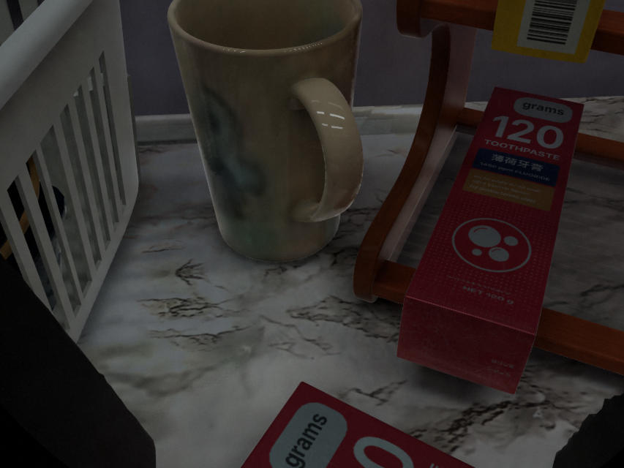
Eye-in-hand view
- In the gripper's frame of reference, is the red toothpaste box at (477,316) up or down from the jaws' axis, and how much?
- Down 2.5 centimetres
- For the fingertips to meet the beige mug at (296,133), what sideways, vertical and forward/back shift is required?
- Left 2.2 centimetres, up 5.1 centimetres, forward 21.9 centimetres
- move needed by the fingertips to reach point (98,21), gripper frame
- Left 11.7 centimetres, up 10.4 centimetres, forward 22.3 centimetres
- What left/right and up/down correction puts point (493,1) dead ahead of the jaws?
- Right 6.2 centimetres, up 10.4 centimetres
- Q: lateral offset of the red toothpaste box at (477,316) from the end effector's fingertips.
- Right 5.5 centimetres
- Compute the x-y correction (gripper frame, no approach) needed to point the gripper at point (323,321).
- Left 0.9 centimetres, down 4.9 centimetres
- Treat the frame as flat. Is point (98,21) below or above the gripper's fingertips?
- Above
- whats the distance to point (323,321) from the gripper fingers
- ~24.8 centimetres
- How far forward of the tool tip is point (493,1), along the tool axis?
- ~18.0 centimetres
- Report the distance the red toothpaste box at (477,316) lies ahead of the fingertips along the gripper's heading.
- ~16.2 centimetres
